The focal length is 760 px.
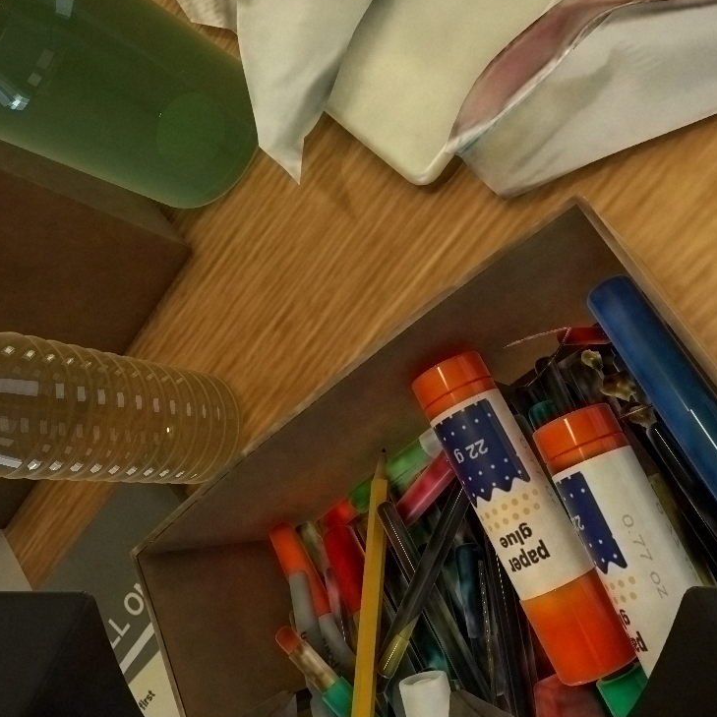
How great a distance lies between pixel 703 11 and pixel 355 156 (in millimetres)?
166

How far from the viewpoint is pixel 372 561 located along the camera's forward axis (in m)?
0.276

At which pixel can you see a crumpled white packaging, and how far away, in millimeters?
(652,70), 284 millimeters

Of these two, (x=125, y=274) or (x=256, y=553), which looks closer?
(x=256, y=553)

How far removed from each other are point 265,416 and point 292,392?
2.0 centimetres

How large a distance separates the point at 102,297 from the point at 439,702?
10.82 inches

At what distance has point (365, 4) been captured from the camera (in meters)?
0.352

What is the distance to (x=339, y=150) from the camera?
386mm

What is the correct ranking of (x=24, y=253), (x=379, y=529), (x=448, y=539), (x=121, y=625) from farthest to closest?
(x=121, y=625), (x=24, y=253), (x=379, y=529), (x=448, y=539)

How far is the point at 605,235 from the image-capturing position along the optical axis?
0.661ft

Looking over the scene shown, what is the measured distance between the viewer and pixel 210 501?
0.266 meters

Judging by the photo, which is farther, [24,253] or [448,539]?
[24,253]

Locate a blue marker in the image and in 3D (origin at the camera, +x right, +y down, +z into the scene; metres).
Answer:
[702, 415], at (0.098, 0.016, 0.216)

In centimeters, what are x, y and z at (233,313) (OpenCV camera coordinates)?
(-6.7, -2.4, 40.7)

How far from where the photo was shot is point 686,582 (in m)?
0.210

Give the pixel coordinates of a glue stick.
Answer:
(595, 505)

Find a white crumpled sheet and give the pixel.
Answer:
(306, 55)

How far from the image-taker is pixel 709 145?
0.292 metres

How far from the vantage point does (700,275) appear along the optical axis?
11.29 inches

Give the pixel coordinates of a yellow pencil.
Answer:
[366, 696]

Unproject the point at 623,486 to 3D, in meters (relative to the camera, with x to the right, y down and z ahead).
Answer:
(0.076, 0.037, 0.218)
